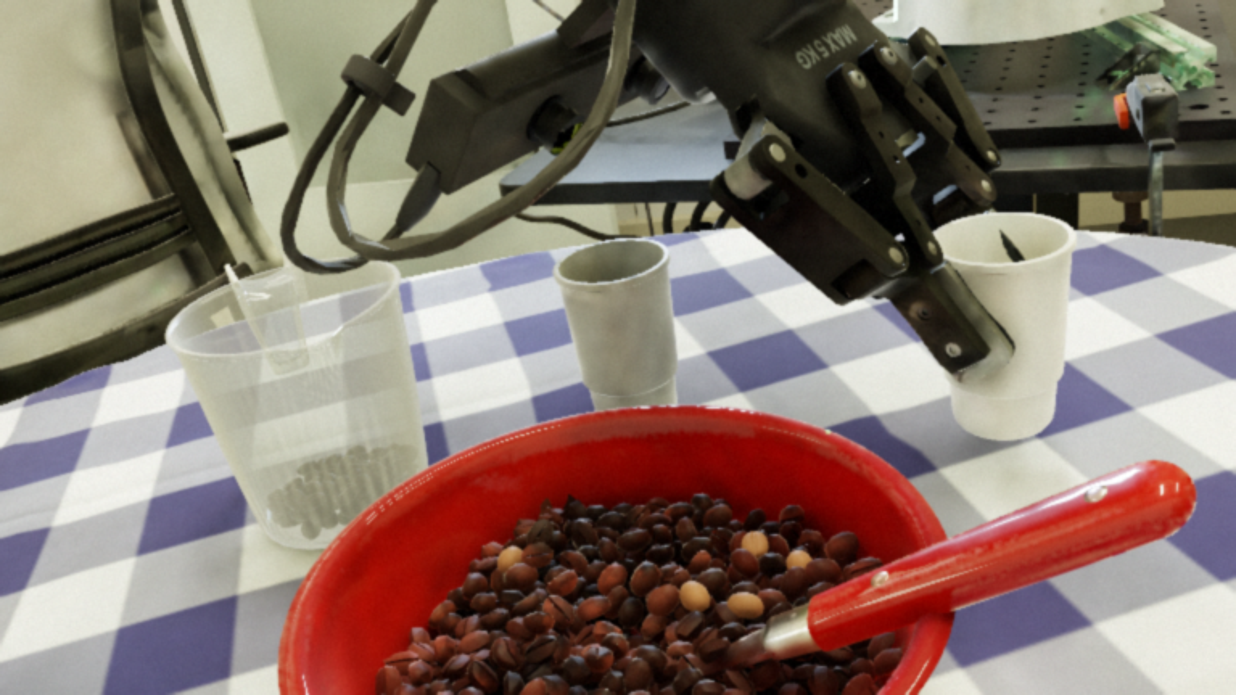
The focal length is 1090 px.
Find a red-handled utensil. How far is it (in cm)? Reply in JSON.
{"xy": [1141, 509], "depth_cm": 21.0}
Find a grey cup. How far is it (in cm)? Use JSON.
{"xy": [615, 353], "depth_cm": 41.0}
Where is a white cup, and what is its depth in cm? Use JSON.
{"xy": [1038, 369], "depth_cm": 35.0}
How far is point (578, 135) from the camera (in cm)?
27.5
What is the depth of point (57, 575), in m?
0.410
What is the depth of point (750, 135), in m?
0.328
